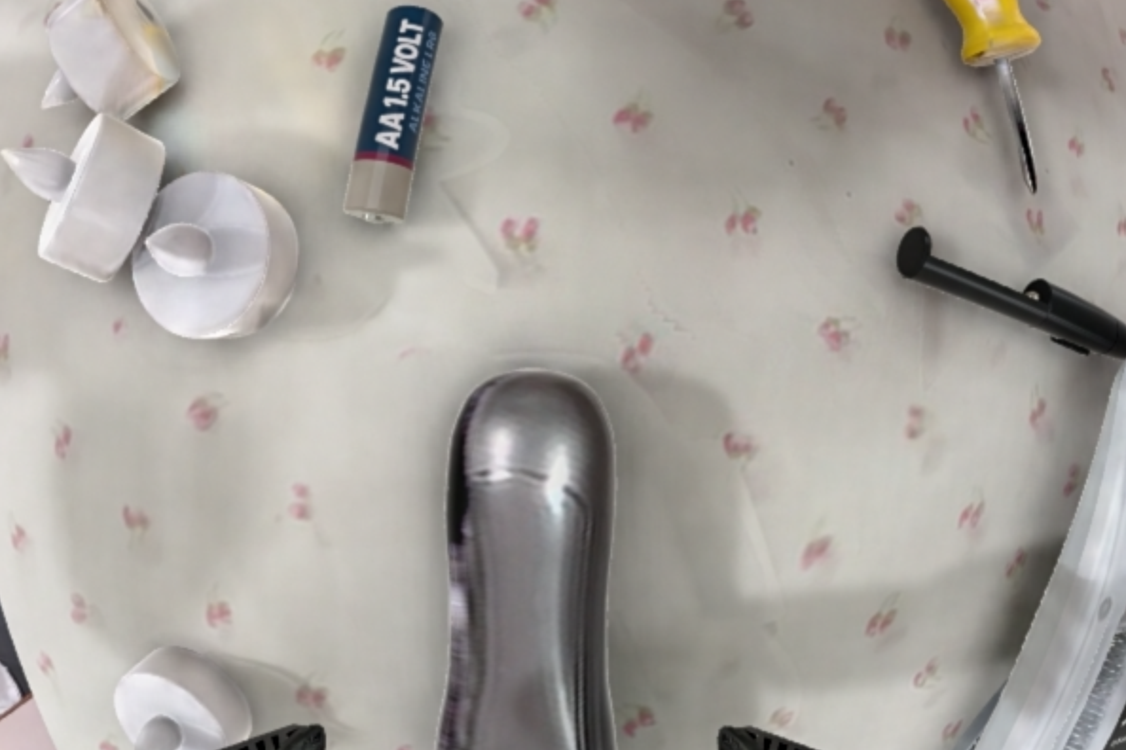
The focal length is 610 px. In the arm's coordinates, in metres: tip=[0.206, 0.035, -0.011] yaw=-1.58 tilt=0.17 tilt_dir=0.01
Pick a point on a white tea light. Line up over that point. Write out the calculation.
White tea light: pixel (201, 237)
Where the gripper would land: (522, 688)
Gap right in the image ≈ -0.065 m
Gap up in the image ≈ 0.088 m
Image right, in the arm's axes = (cos(yaw), sin(yaw)) = (cos(-1.58), sin(-1.58)) = (-0.009, -1.000)
Image up, in the arm's axes = (-sin(yaw), cos(yaw)) = (1.000, -0.009)
Move = gap right × image right + gap up × image up = -0.065 × (-0.009, -1.000) + 0.088 × (1.000, -0.009) = (0.089, 0.064) m
Goal = tip + move = (0.206, 0.035) + (0.089, 0.064) = (0.295, 0.099) m
Distance to move = √(0.089² + 0.064²) = 0.110 m
Lined up before the move (within 0.02 m)? 0.110 ≥ 0.02, so no
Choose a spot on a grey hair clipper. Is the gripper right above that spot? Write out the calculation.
Grey hair clipper: pixel (535, 455)
Where the gripper would land: (522, 688)
Gap right in the image ≈ 0.003 m
Gap up in the image ≈ 0.047 m
Image right, in the arm's axes = (cos(yaw), sin(yaw)) = (cos(-1.58), sin(-1.58)) = (-0.009, -1.000)
Image up, in the arm's axes = (-sin(yaw), cos(yaw)) = (1.000, -0.009)
Move = gap right × image right + gap up × image up = 0.003 × (-0.009, -1.000) + 0.047 × (1.000, -0.009) = (0.047, -0.003) m
Goal = tip + move = (0.206, 0.035) + (0.047, -0.003) = (0.253, 0.032) m
Distance to move = √(0.047² + (-0.003)²) = 0.047 m
Lined up (within 0.02 m)? 0.047 ≥ 0.02, so no
